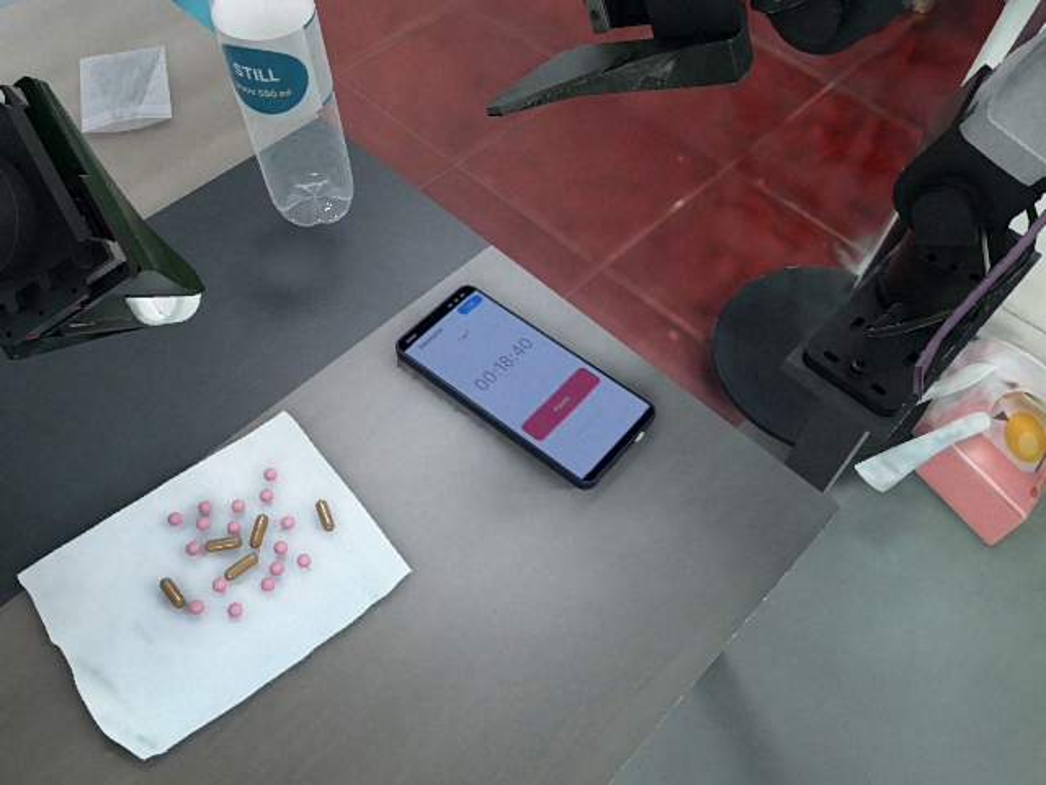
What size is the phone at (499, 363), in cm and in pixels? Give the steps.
Real size ≈ 16.6 cm
Edges: (428, 312), (625, 453)
Apparent size = sqrt((625 - 428)^2 + (453 - 312)^2) = 242 px
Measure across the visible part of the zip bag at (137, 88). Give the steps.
Real size ≈ 7.0 cm
Edges: (80, 95), (168, 85)
Apparent size = sqrt((168 - 80)^2 + (95 - 85)^2) = 89 px
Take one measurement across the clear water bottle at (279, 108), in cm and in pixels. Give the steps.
Real size ≈ 6.1 cm
Edges: (243, 117), (334, 96)
Apparent size = sqrt((334 - 243)^2 + (117 - 96)^2) = 93 px
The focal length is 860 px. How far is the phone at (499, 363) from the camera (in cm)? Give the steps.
Distance from the camera = focal length * real size / apparent size = 860 * 16.6 / 242 = 59.0 cm
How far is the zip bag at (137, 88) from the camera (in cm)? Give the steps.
Distance from the camera = focal length * real size / apparent size = 860 * 7.0 / 89 = 67.6 cm
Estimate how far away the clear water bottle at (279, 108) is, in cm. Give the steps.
Distance from the camera = focal length * real size / apparent size = 860 * 6.1 / 93 = 56.4 cm
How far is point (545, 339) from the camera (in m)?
0.57
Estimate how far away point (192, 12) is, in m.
1.62
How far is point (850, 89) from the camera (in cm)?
193.7
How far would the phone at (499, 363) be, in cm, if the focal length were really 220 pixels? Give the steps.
Distance from the camera = focal length * real size / apparent size = 220 * 16.6 / 242 = 15.1 cm
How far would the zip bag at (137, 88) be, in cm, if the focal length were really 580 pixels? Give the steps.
Distance from the camera = focal length * real size / apparent size = 580 * 7.0 / 89 = 45.6 cm
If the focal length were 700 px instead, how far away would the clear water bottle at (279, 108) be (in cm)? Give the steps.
Distance from the camera = focal length * real size / apparent size = 700 * 6.1 / 93 = 45.9 cm
